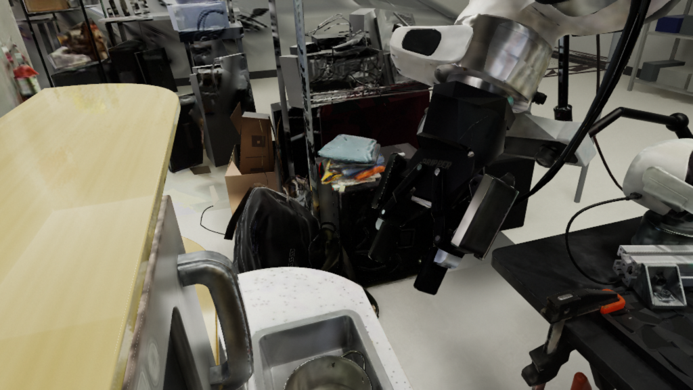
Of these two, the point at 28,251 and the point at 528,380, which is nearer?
the point at 28,251

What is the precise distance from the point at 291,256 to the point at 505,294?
2.706ft

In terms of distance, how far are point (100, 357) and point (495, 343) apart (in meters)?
1.435

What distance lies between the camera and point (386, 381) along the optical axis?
0.603m

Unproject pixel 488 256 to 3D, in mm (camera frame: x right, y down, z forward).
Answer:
(607, 264, 1790)

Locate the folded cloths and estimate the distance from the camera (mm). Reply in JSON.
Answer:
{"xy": [362, 161], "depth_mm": 1377}

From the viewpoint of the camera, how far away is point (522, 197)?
0.336 meters

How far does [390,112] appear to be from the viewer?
214.2 centimetres

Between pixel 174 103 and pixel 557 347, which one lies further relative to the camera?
pixel 557 347

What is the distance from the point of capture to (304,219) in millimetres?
1470

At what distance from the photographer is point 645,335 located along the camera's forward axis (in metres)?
0.474

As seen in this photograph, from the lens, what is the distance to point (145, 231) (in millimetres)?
195

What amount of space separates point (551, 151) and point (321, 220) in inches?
56.28

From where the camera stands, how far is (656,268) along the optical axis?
0.516 m

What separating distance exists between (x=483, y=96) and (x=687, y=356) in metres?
0.368

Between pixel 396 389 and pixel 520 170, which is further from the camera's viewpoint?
pixel 520 170

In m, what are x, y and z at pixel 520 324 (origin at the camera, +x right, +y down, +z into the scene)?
(0.597, 0.446, 1.445)

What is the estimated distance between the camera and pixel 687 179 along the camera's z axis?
52.5 cm
